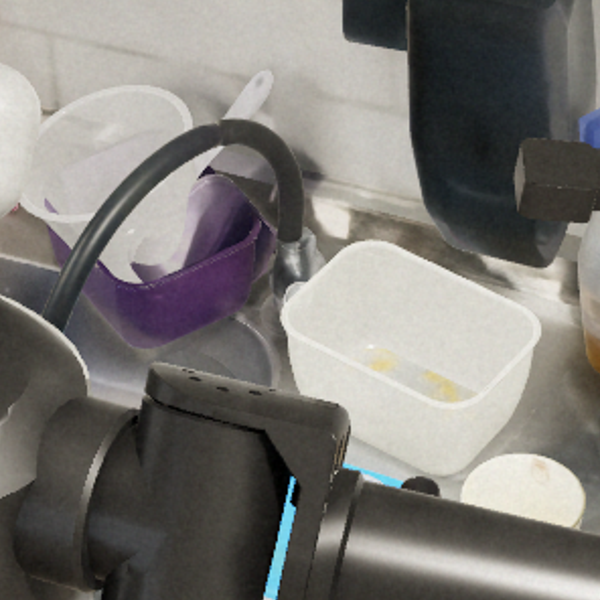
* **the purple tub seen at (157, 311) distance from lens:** 8.2 feet
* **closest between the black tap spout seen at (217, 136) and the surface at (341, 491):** the surface at (341, 491)
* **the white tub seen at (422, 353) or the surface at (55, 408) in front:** the surface at (55, 408)
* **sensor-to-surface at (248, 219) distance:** 8.3 feet
